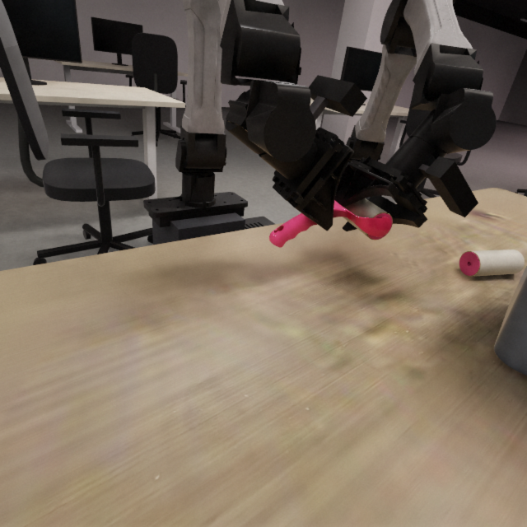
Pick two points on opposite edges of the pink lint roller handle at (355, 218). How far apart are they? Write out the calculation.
Physical span ~ 8.2 cm
Edge pixels: (333, 211), (389, 229)
Apparent span = sqrt((389 - 333)**2 + (229 - 211)**2) = 59 px
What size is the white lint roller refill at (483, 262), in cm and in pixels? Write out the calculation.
Physical span ~ 10.7 cm
Edge pixels: (459, 264), (524, 260)
Apparent span = sqrt((524 - 459)**2 + (264 - 260)**2) = 65 px
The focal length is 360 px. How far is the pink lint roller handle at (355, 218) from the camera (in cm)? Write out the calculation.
Distance = focal length * physical span / apparent span = 360 * 8.2 / 59 = 50.0 cm
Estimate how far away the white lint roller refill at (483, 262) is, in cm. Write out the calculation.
Distance = focal length * physical span / apparent span = 360 * 10.7 / 65 = 59.3 cm
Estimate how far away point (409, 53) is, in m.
0.70
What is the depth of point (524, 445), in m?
0.33
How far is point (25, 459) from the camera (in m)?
0.27
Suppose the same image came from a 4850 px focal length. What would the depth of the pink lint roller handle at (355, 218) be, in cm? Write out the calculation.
Distance = focal length * physical span / apparent span = 4850 * 8.2 / 59 = 674.1 cm
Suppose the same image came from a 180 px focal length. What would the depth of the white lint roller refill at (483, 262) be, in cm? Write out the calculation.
Distance = focal length * physical span / apparent span = 180 * 10.7 / 65 = 29.6 cm
